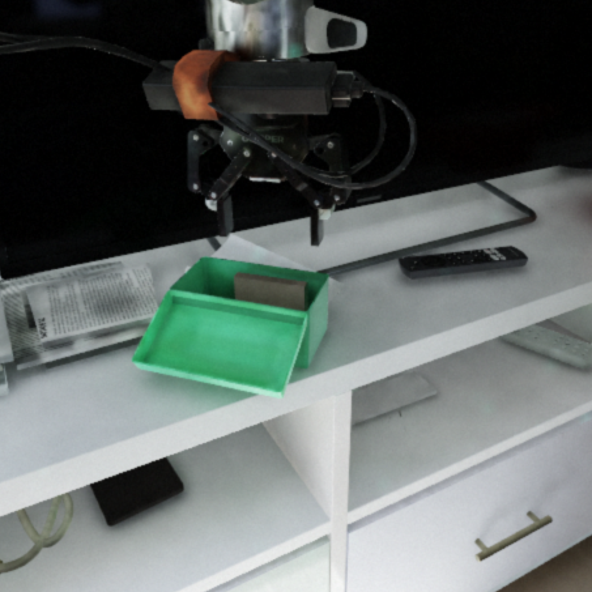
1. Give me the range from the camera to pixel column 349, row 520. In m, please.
The depth is 0.673 metres.
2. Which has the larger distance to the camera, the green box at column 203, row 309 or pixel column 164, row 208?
Farther: pixel column 164, row 208
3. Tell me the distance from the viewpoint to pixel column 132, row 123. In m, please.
Approximately 0.619 metres.
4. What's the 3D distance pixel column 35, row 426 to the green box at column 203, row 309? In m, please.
Looks like 0.172 metres.
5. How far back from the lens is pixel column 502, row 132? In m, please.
Maybe 0.889 metres.
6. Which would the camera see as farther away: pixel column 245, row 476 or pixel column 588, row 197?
Pixel column 588, row 197, it's more distant.
